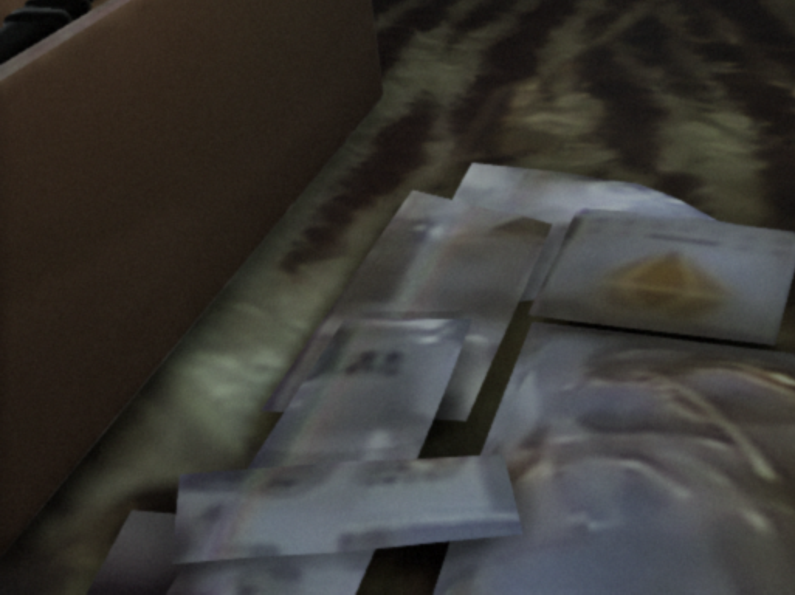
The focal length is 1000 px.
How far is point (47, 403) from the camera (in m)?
0.136
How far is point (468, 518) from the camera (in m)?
0.120
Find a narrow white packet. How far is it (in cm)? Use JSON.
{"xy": [357, 510], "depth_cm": 12.2}
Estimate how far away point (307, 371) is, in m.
0.157
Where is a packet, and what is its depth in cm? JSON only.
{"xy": [752, 295], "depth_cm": 16.3}
